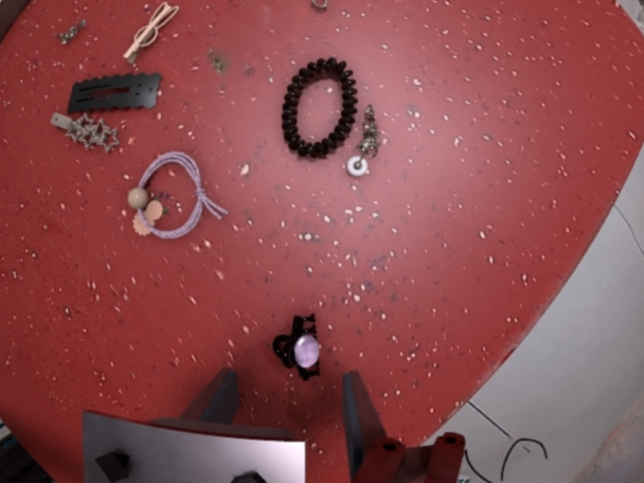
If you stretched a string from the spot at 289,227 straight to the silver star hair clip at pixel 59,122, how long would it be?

198 mm

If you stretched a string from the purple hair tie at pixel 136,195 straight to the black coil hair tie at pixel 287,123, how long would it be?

105 mm

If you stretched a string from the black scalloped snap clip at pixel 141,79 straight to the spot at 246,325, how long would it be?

185 mm

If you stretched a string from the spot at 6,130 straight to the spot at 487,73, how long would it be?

401 mm

